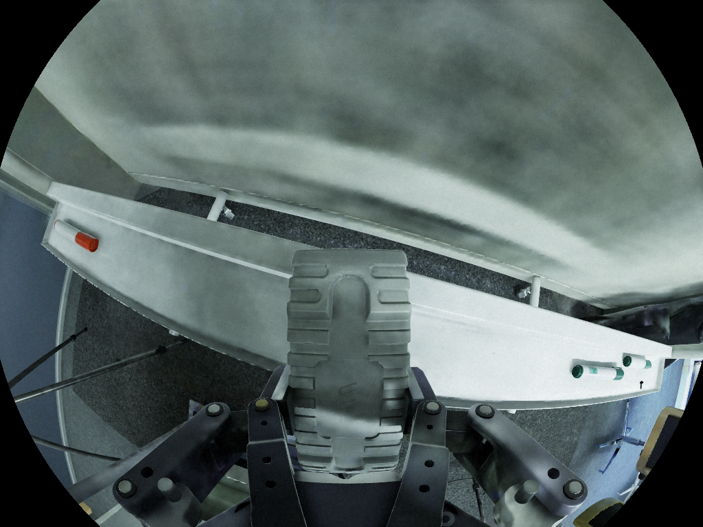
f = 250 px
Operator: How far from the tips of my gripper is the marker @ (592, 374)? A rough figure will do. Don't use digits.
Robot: twelve inches
